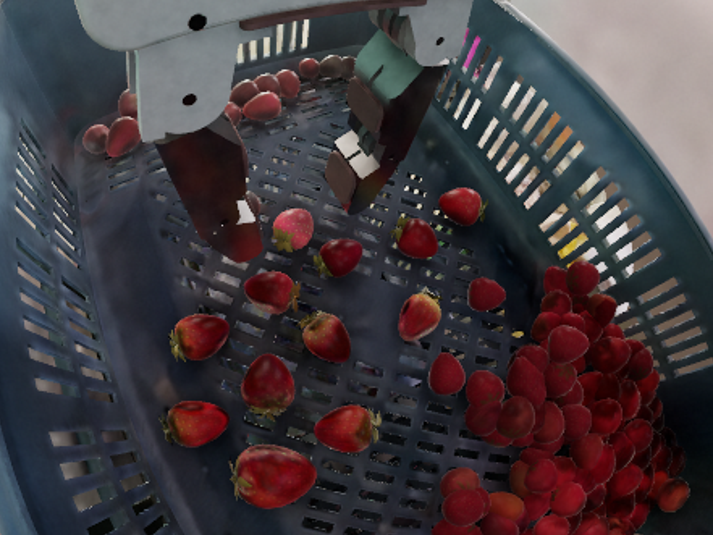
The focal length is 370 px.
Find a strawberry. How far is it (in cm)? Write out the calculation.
Position in the image: (427, 315)
Edges: (418, 339), (422, 292)
Apparent size = √((422 - 418)² + (339 - 292)²) = 47 px
Real size ≈ 3.2 cm
Distance from the camera = focal length × real size / apparent size = 370 × 3.2 / 47 = 25.2 cm
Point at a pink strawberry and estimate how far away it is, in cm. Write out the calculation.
Position in the image: (299, 222)
Edges: (287, 251), (298, 208)
Apparent size = √((298 - 287)² + (251 - 208)²) = 44 px
Real size ≈ 3.2 cm
Distance from the camera = focal length × real size / apparent size = 370 × 3.2 / 44 = 26.9 cm
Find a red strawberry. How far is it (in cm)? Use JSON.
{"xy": [201, 417], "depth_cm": 19.0}
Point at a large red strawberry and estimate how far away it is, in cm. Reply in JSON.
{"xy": [275, 476], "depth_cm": 16.8}
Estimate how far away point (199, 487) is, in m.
0.18
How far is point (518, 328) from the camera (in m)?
0.26
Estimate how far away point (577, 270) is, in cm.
22.0
